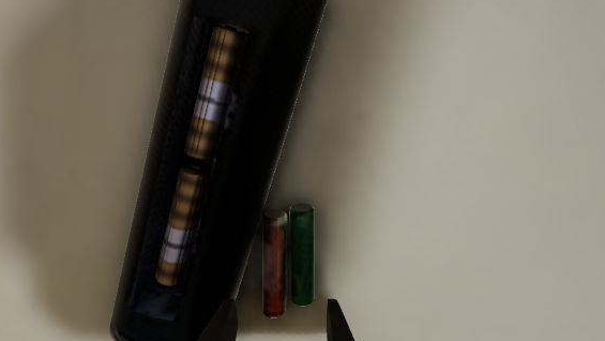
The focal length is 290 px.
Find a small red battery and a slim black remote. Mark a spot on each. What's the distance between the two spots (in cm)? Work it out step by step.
Small red battery: pixel (273, 251), depth ≈ 11.8 cm
Slim black remote: pixel (217, 68), depth ≈ 10.0 cm
Gap in the image plane ≈ 7.3 cm
Depth gap = 11.8 - 10.0 = 1.8 cm
Distance = √(gap in the image plane² + depth gap²) = √(7.3² + 1.8²) = 7.5 cm
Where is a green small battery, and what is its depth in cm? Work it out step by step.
Position in the image: (304, 254)
Opposite edges: (301, 202), (301, 306)
Size in the image = 306 - 202 = 104 px
True size ≈ 4.3 cm
Distance from the camera = focal length · true size / size in the image = 290 · 4.3 / 104 = 12.0 cm
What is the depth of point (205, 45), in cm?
11.1
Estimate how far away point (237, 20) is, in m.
0.097
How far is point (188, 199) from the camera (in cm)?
10.7
